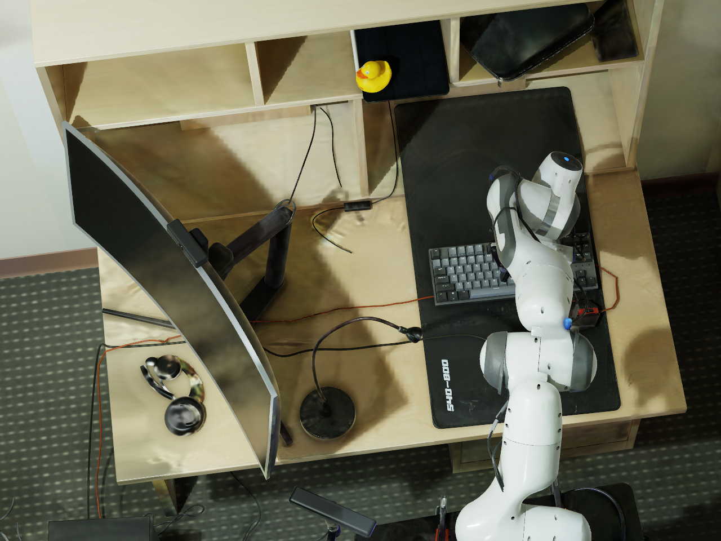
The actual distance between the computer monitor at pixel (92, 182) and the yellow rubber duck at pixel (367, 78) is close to 60 centimeters.
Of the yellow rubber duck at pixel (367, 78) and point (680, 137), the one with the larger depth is point (680, 137).
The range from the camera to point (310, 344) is 447 centimeters.
